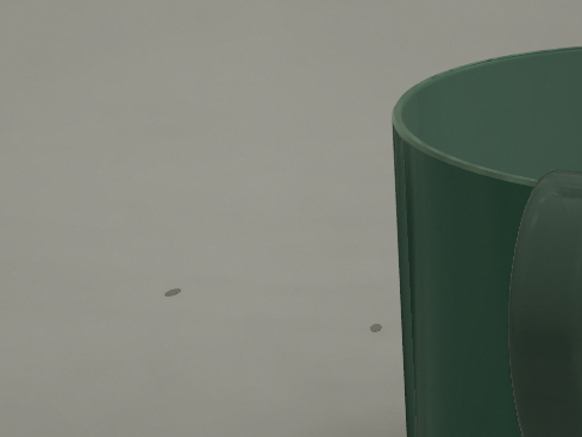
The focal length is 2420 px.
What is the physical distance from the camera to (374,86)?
897 millimetres

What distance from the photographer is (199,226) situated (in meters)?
0.73

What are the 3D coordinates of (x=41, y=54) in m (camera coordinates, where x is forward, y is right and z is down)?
(0.954, -0.098, -0.065)

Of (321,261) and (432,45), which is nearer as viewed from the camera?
(321,261)

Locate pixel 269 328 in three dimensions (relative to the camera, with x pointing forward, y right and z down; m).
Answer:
(0.647, -0.006, 0.029)

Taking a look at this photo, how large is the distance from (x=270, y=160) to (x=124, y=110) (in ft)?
0.28

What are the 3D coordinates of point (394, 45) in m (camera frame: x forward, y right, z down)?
(0.959, 0.041, -0.068)

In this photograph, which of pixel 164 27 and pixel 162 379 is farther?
pixel 164 27

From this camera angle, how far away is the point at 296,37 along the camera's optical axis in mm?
975

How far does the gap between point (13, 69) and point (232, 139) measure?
13.7cm

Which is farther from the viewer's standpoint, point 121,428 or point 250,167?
point 250,167

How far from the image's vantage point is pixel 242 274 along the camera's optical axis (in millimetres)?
690

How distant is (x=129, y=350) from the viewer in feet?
2.07

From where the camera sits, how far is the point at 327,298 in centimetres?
66.9

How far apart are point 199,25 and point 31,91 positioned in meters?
0.12

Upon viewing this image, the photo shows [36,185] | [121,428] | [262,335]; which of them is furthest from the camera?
[36,185]

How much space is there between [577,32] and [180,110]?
19.3 centimetres

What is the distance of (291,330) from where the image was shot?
64.5 cm

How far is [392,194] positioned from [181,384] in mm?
173

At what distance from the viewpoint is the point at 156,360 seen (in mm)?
625

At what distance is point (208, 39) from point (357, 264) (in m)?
0.29

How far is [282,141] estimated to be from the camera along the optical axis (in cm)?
82.6

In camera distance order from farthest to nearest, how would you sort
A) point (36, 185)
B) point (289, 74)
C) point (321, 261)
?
point (289, 74), point (36, 185), point (321, 261)
